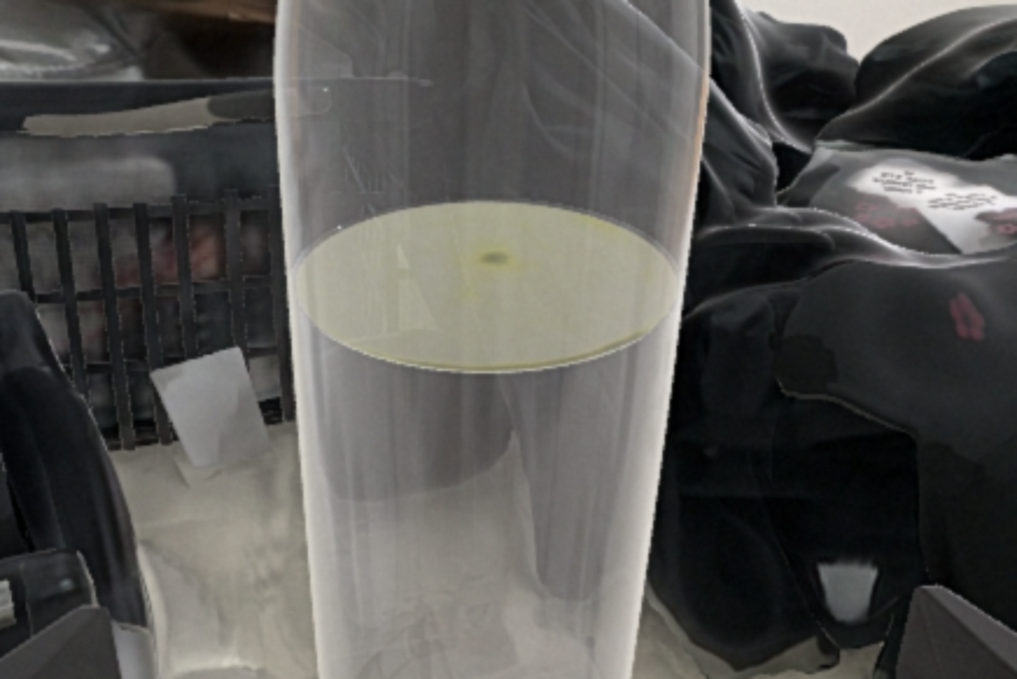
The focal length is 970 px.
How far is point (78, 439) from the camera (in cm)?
26.8
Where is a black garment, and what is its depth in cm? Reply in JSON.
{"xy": [868, 353], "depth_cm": 30.5}
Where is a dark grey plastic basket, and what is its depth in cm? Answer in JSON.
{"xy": [222, 432], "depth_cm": 36.5}
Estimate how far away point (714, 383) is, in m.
0.31
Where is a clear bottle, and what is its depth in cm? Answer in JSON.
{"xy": [458, 180], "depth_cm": 16.4}
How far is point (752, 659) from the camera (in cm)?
30.8
